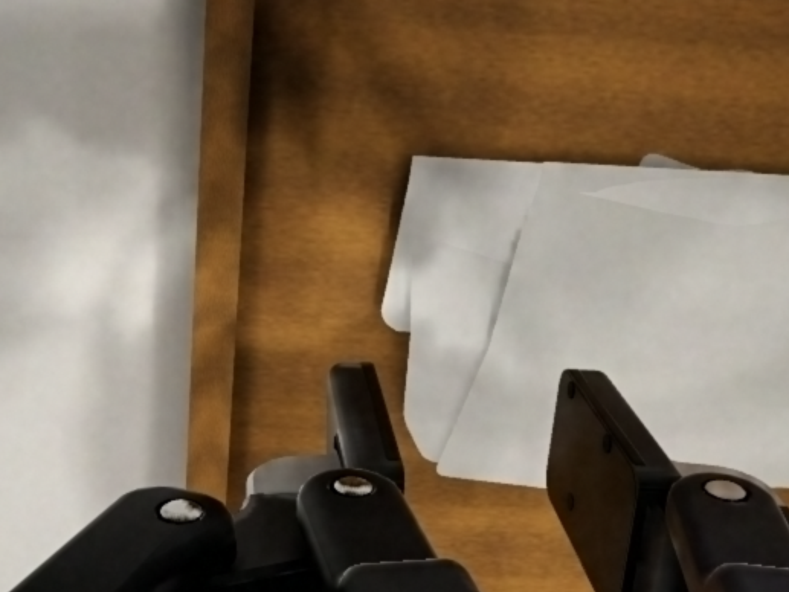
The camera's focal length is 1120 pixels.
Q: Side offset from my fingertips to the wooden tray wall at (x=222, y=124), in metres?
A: 0.037 m left to line up with the wooden tray wall at (x=222, y=124).
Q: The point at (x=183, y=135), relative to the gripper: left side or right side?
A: It's left for the point at (x=183, y=135).
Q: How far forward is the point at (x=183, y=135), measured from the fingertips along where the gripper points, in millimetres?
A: Around 63 mm to go.
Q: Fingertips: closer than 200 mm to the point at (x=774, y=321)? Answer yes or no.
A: Yes
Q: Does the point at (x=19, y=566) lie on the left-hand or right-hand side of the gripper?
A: My answer: left.
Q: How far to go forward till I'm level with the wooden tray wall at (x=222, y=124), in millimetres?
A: Approximately 39 mm.
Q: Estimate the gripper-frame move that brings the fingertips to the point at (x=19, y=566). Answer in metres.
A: The fingertips will meet the point at (x=19, y=566) after a gripper-frame move of 0.086 m left, 0.066 m down and 0.063 m forward.
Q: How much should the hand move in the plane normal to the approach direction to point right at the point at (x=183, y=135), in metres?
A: The alignment correction needed for the point at (x=183, y=135) in the gripper's frame is 0.045 m left and 0.031 m up.
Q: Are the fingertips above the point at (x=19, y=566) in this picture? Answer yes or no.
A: Yes.
